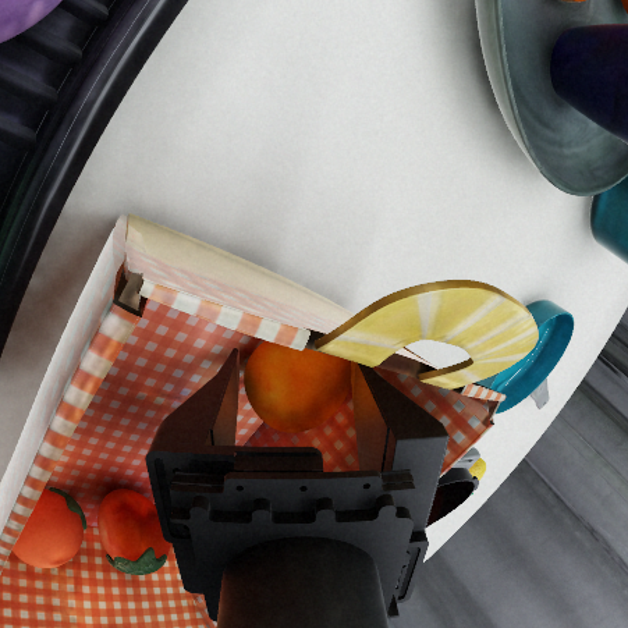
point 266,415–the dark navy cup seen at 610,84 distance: 240mm
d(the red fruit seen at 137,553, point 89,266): 161mm
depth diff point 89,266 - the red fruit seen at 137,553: -40mm
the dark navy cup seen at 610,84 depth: 167mm
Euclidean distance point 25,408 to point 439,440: 201mm
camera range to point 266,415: 207mm
